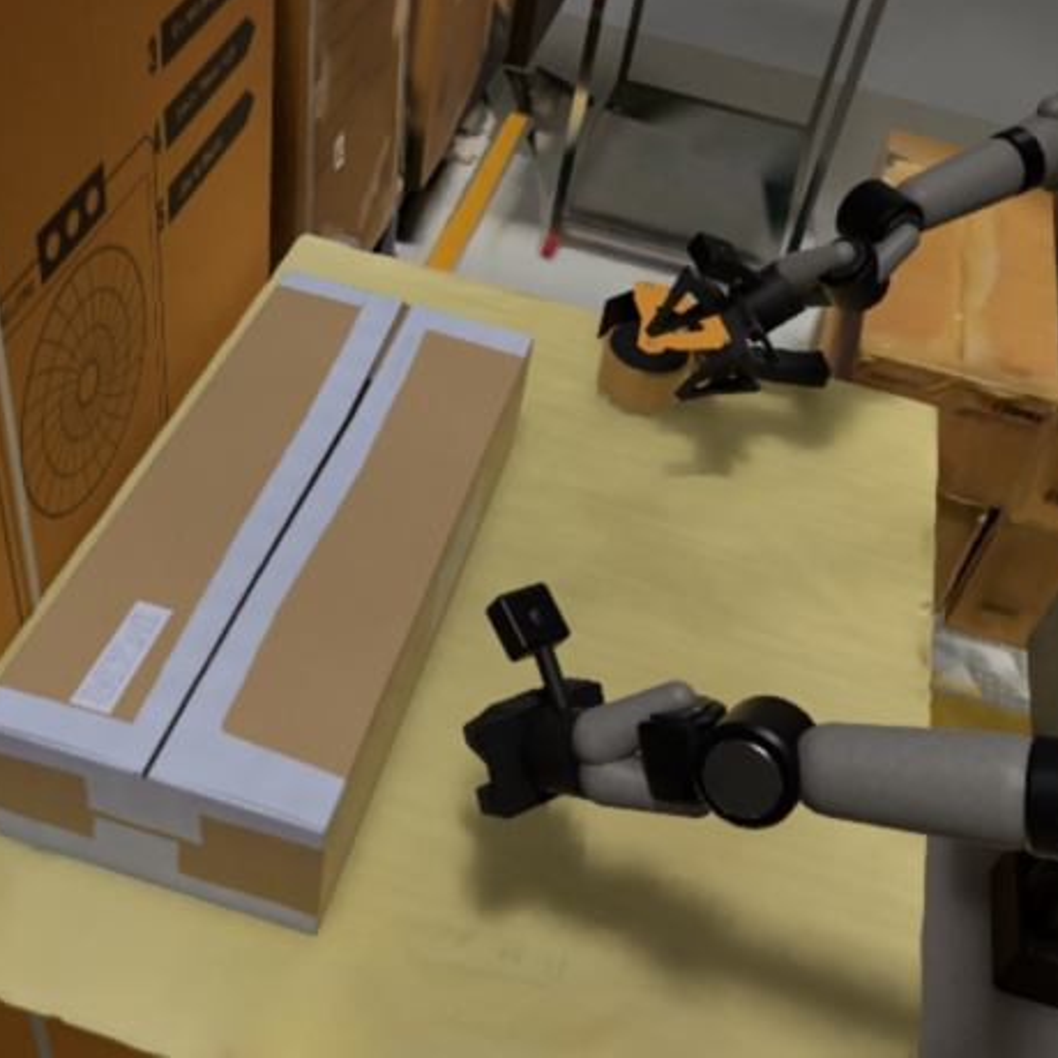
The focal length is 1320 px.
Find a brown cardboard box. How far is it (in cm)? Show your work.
Pixel: (321, 625)
Edge pixels: (108, 522), (430, 651)
Apparent size = √((430 - 108)² + (651 - 522)²) = 347 px
True size ≈ 28.4 cm
Depth = focal length × true size / apparent size = 1320 × 28.4 / 347 = 108.0 cm
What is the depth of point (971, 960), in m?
1.450
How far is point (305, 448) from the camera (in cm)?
114.6
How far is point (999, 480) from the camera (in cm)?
184.2
